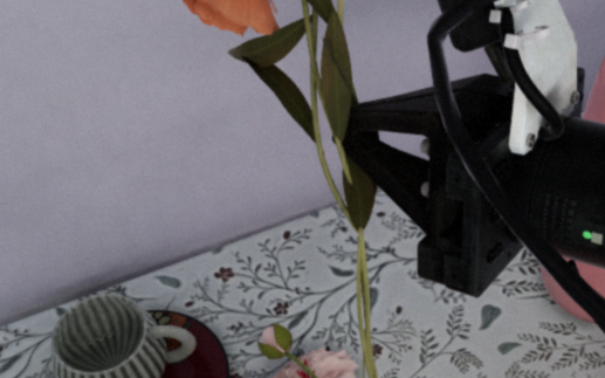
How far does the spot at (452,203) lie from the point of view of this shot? 39.5 cm.
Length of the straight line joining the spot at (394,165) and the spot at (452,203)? 5.7 cm.
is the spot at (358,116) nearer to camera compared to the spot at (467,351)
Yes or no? Yes.
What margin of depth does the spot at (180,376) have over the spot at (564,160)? 56.6 cm.
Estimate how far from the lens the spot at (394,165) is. 44.6 cm.
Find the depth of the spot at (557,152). 37.7 cm.
